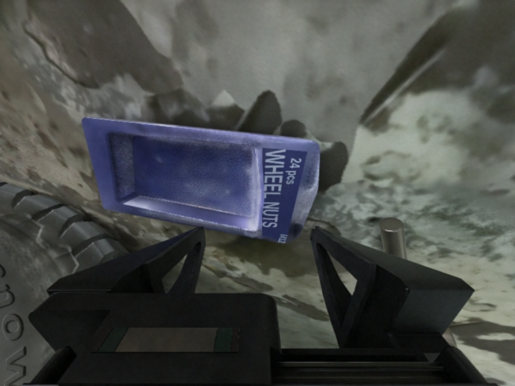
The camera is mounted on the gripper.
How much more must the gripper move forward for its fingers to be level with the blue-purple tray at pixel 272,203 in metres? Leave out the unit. 0.054
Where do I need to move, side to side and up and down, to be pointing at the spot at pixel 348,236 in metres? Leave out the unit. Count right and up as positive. 0.116, -0.061
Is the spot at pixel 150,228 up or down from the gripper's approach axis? down
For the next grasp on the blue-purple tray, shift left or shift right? right
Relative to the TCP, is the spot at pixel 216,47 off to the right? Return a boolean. False
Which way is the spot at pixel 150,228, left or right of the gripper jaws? left
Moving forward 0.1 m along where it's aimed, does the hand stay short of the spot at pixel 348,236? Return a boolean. False
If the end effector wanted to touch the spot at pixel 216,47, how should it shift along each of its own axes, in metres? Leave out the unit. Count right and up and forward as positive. -0.032, 0.129, 0.058
